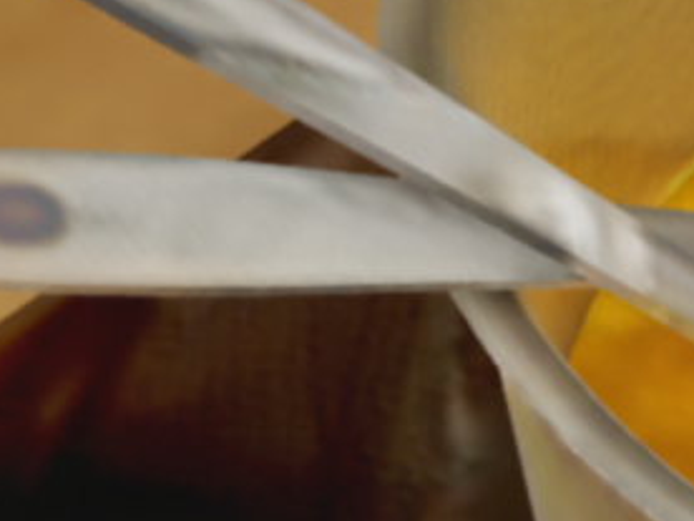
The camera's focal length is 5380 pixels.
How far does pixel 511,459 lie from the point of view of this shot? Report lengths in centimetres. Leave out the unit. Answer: 70.7
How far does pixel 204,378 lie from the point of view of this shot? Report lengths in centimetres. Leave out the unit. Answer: 71.7
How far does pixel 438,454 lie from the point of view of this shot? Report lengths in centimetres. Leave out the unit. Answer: 70.8
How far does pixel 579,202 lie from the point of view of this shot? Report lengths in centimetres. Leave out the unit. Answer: 58.9
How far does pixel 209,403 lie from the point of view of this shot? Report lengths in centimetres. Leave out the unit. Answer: 71.5
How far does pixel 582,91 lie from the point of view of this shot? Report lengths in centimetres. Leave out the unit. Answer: 67.3
